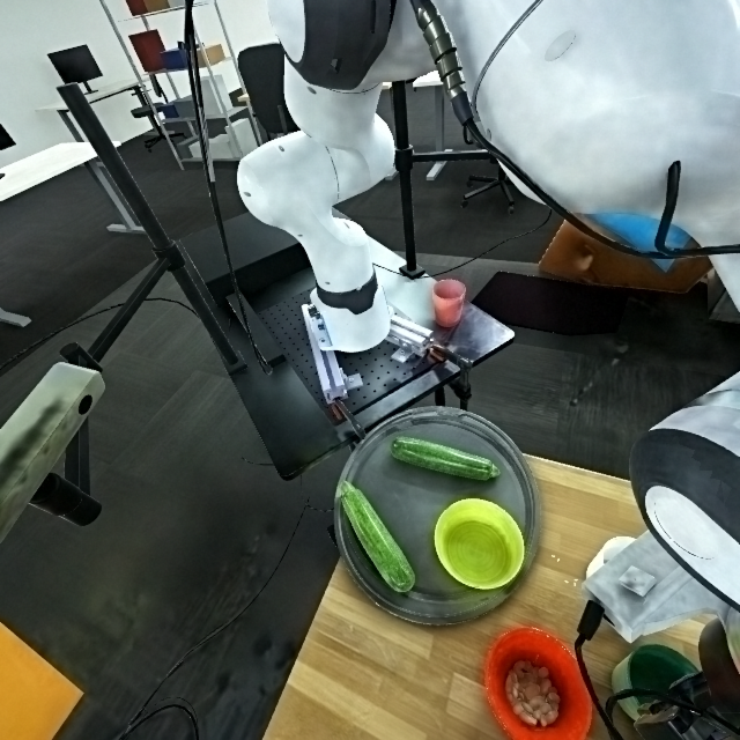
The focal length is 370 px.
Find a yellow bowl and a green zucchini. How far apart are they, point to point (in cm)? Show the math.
Yellow bowl: pixel (482, 530), depth: about 56.9 cm
Green zucchini: pixel (438, 456), depth: about 62.4 cm
Gap in the image plane: about 11.6 cm
Depth gap = 62.4 - 56.9 = 5.5 cm
Straight-line distance = sqrt(gap in the image plane^2 + depth gap^2) = sqrt(11.6^2 + 5.5^2) = 12.8 cm
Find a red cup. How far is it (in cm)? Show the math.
Location: (448, 301)
Edges: (449, 279), (449, 327)
Apparent size = 327 - 279 = 48 px
Physical size: about 11.1 cm
Depth = focal length * physical size / apparent size = 370 * 11.1 / 48 = 85.6 cm
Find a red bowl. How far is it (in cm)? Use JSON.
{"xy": [538, 644], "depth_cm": 45.4}
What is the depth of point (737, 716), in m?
0.25
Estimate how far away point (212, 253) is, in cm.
113.2
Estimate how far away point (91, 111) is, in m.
0.53
